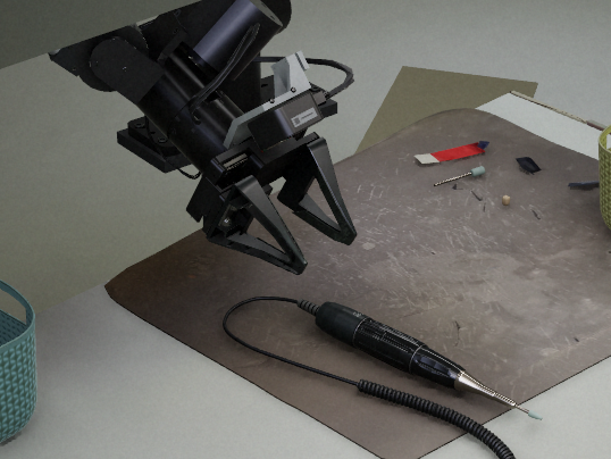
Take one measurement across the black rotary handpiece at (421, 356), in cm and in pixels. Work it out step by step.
Actual span ≈ 2.5 cm
Edge pixels: (413, 374), (427, 345)
Span in pixels = √((427 - 413)² + (374 - 345)²) = 32 px
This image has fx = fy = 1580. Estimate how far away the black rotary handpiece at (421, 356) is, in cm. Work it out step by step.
Distance = focal length · actual span / span in pixels = 1580 · 2.5 / 32 = 123.4 cm
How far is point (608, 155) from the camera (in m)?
1.342
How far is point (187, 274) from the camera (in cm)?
132.3
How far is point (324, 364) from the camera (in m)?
1.217
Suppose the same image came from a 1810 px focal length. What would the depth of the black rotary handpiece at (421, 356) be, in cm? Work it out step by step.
Distance = focal length · actual span / span in pixels = 1810 · 2.5 / 32 = 141.4 cm
